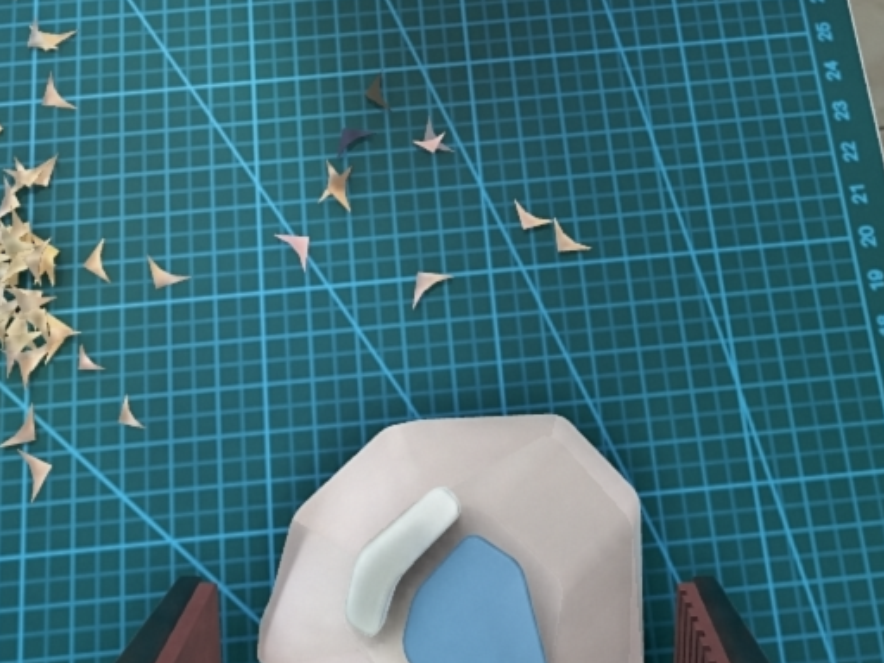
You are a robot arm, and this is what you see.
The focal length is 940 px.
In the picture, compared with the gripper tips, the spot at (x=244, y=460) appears higher.
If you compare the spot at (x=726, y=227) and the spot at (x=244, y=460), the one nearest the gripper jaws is the spot at (x=244, y=460).
